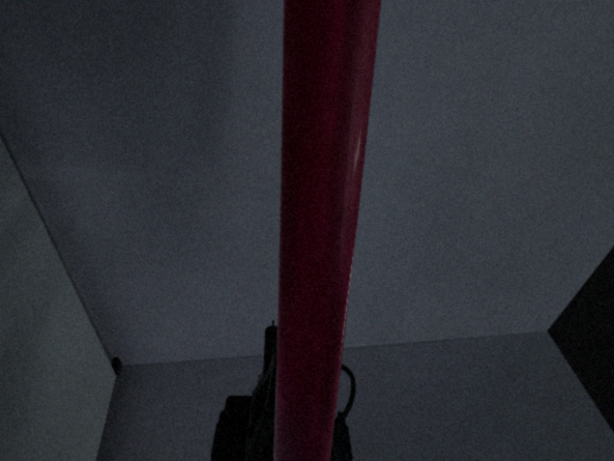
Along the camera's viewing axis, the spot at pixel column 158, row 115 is 0.483 meters out.
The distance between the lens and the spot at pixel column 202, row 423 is 0.759 meters.
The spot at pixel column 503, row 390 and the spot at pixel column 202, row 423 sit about 0.609 meters from each other.
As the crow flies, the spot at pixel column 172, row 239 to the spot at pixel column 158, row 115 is 0.205 meters.
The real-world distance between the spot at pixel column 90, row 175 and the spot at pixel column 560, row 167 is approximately 0.679 meters.
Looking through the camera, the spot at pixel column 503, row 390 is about 0.844 meters away.
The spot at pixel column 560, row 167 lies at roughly 0.624 meters from the camera.
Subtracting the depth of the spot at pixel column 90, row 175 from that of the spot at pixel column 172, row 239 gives 0.093 meters.
